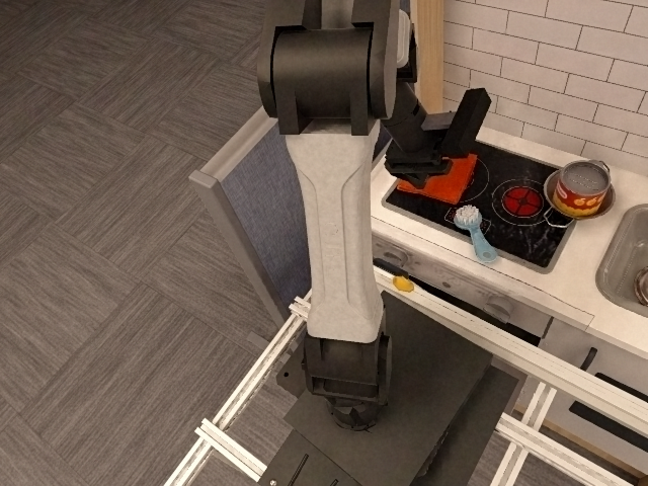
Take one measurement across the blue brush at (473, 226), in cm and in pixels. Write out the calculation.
Physical size ≈ 9.4 cm
Edge pixels: (460, 207), (495, 259)
Size in pixels = √((495 - 460)² + (259 - 207)²) = 63 px
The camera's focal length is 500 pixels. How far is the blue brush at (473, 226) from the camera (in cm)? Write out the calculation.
Distance = focal length × physical size / size in pixels = 500 × 9.4 / 63 = 74.6 cm
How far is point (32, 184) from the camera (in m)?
1.997
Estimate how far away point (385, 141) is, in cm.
105.8
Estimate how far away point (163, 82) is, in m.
2.225
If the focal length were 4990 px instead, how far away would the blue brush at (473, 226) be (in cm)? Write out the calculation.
Distance = focal length × physical size / size in pixels = 4990 × 9.4 / 63 = 744.5 cm
